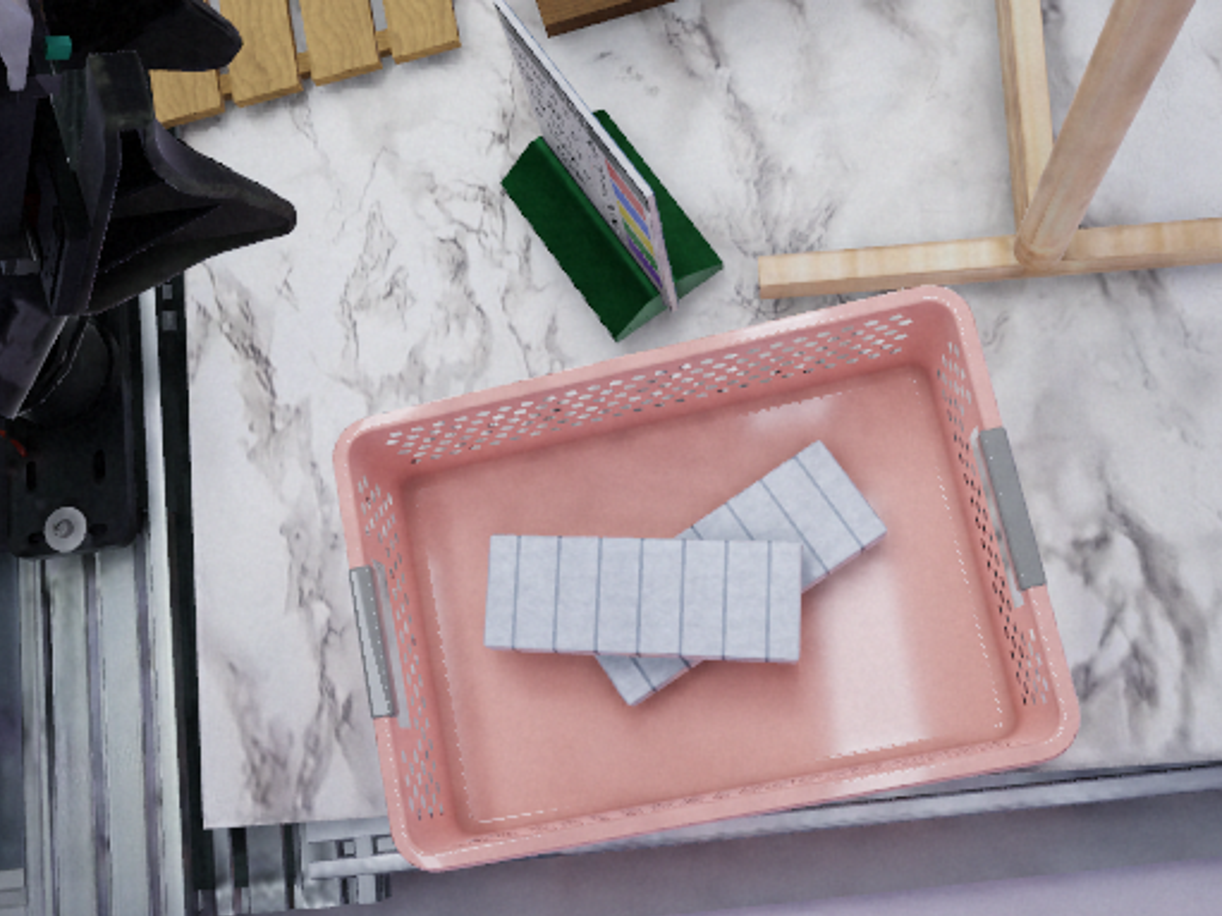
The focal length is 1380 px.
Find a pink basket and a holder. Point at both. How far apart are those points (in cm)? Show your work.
Pink basket: pixel (936, 630), depth ≈ 66.1 cm
Holder: pixel (601, 264), depth ≈ 70.8 cm
Difference in the image plane ≈ 24.2 cm
Depth difference = 70.8 - 66.1 = 4.7 cm
Total distance = √(difference in the image plane² + depth difference²) = √(24.2² + 4.7²) = 24.7 cm
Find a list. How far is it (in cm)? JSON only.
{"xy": [577, 151], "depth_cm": 65.2}
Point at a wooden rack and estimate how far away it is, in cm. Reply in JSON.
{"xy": [1106, 106], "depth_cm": 50.3}
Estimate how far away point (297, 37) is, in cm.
79.3
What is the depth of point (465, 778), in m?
0.693
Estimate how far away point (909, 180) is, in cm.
70.6
